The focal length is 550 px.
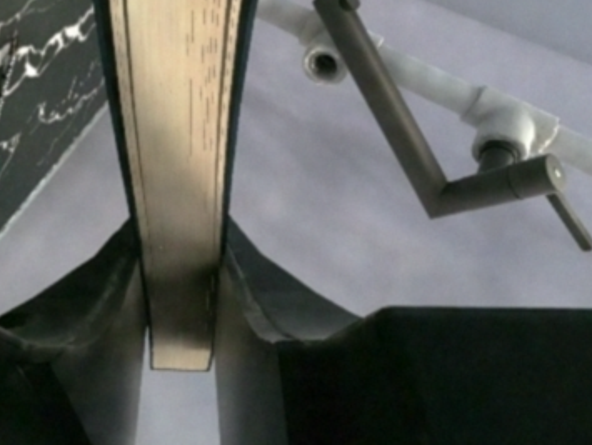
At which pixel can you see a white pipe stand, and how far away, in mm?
[372, 65], 415 mm

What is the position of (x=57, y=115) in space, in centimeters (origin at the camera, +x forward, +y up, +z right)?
(37.7, 8.0, -17.8)

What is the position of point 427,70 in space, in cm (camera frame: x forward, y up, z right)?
(45.8, 12.2, 9.9)

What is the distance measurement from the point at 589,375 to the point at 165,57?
0.192 feet

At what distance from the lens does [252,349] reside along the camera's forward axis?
71mm

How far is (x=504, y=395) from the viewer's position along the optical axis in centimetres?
3.6

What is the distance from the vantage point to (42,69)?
0.328m

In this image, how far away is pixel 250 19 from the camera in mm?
70

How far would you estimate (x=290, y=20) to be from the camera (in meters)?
0.451

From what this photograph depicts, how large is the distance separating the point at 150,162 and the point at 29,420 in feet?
0.161

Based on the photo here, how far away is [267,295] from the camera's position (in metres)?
0.089

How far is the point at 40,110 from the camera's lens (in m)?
0.351

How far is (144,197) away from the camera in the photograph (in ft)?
0.307
